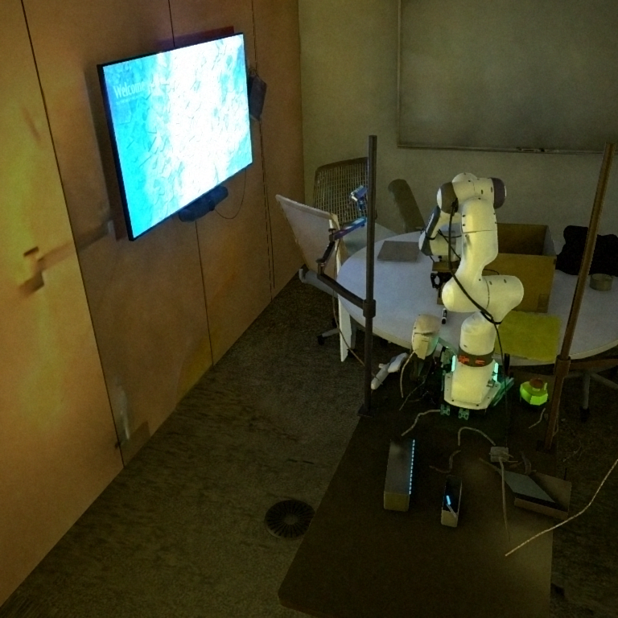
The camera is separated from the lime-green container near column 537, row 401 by 7 feet.
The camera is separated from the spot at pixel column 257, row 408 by 11 feet.
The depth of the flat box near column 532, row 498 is 6 feet.
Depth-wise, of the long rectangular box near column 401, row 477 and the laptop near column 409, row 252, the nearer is the long rectangular box.
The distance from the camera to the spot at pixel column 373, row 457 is 6 feet.
